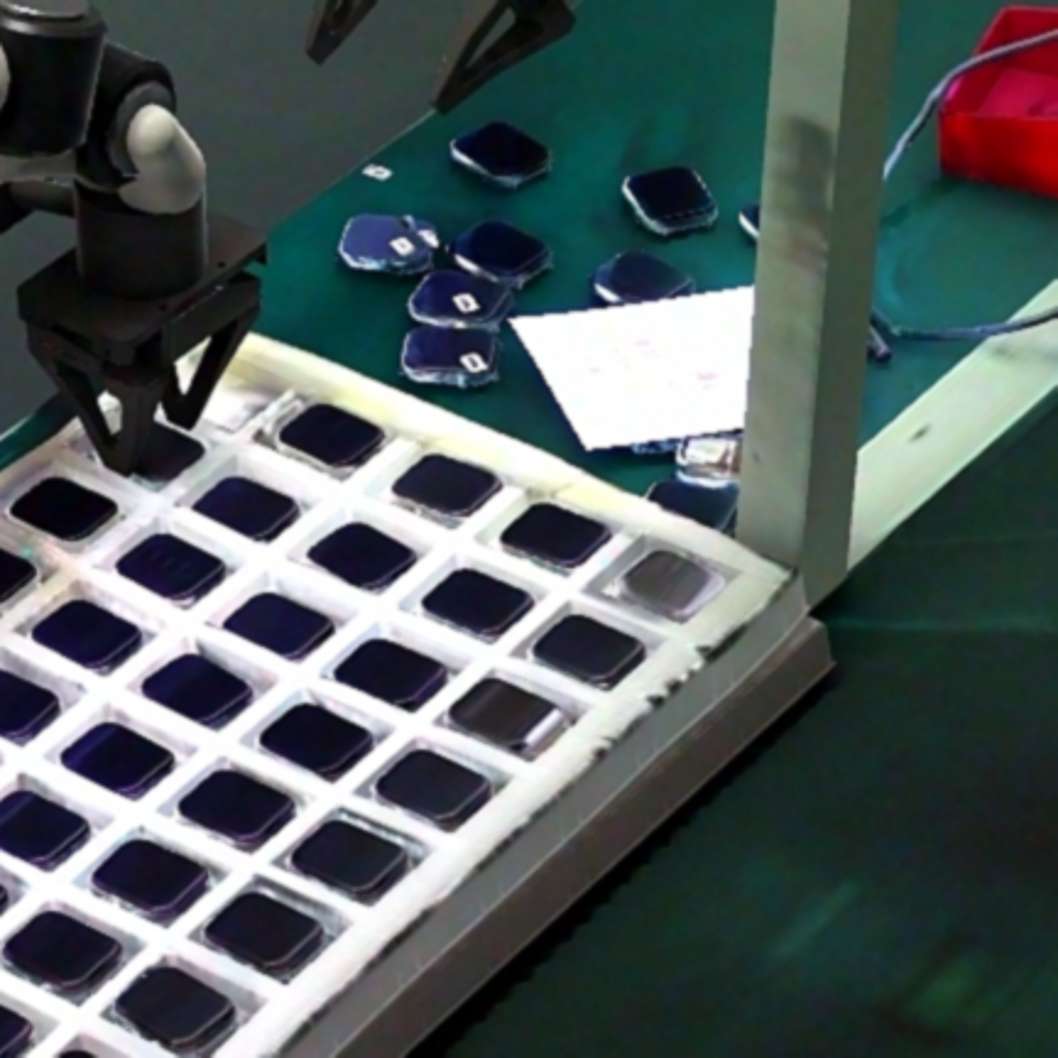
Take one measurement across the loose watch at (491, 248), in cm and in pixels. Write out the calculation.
Physical size ≈ 4.5 cm
Edge pixels: (460, 235), (541, 270)
Apparent size = √((541 - 460)² + (270 - 235)²) = 88 px
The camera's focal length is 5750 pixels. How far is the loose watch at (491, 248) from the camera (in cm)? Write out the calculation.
Distance = focal length × physical size / apparent size = 5750 × 4.5 / 88 = 294.0 cm
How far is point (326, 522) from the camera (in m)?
2.547
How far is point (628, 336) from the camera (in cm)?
270.8
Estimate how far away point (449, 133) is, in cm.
286.9
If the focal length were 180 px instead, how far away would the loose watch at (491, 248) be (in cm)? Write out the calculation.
Distance = focal length × physical size / apparent size = 180 × 4.5 / 88 = 9.2 cm
